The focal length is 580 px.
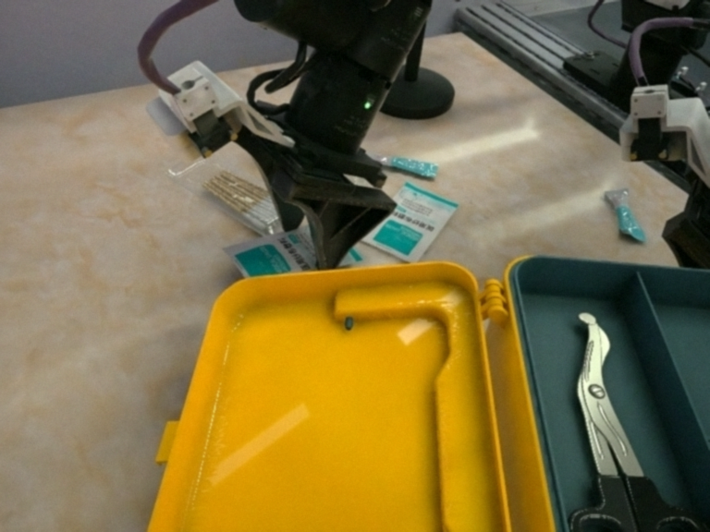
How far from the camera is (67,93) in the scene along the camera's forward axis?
715 millimetres

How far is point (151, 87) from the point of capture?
0.677 metres

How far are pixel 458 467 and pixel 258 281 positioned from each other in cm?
16.4

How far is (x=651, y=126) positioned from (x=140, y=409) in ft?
1.257

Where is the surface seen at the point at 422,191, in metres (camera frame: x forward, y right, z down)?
(0.569, 0.067, -0.073)

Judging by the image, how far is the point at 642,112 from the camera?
1.203 ft

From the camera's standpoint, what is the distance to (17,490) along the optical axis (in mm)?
342

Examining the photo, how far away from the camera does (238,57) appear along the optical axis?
792 mm

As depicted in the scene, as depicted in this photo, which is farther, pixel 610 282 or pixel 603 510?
pixel 610 282

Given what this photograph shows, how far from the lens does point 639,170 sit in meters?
0.629

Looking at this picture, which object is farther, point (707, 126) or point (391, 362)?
point (707, 126)

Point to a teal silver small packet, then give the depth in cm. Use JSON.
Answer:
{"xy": [622, 197], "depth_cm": 57.9}

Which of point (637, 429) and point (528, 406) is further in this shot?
point (637, 429)

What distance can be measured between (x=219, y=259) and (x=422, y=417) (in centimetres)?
25.6

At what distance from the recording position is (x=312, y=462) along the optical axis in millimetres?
290

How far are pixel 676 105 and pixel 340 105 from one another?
23.3 cm

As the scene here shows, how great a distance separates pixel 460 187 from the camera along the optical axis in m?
0.584

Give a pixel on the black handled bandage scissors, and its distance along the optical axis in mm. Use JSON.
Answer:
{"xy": [616, 494], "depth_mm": 254}

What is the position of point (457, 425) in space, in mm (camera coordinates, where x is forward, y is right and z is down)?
(280, 50, 77)
